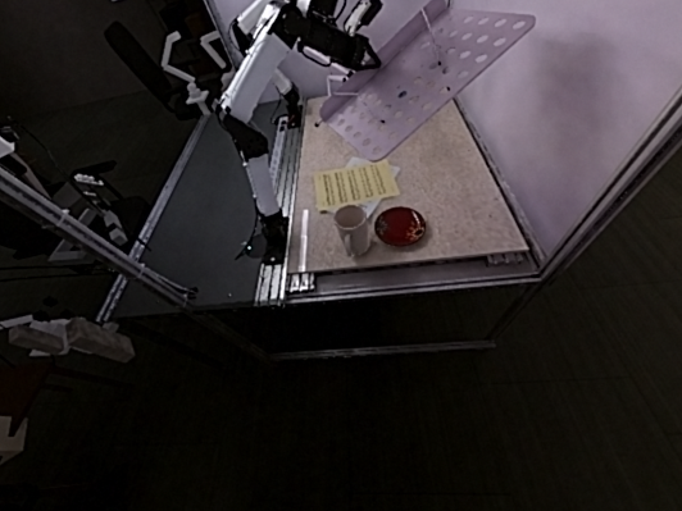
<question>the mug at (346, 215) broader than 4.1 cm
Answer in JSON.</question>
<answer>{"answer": true}</answer>
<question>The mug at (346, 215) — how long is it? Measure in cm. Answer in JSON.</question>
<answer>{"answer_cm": 15.4}</answer>
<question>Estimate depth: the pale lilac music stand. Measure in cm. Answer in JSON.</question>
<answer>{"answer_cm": 65.8}</answer>
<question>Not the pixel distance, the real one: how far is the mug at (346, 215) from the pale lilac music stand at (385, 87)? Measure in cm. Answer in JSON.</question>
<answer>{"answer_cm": 35.1}</answer>
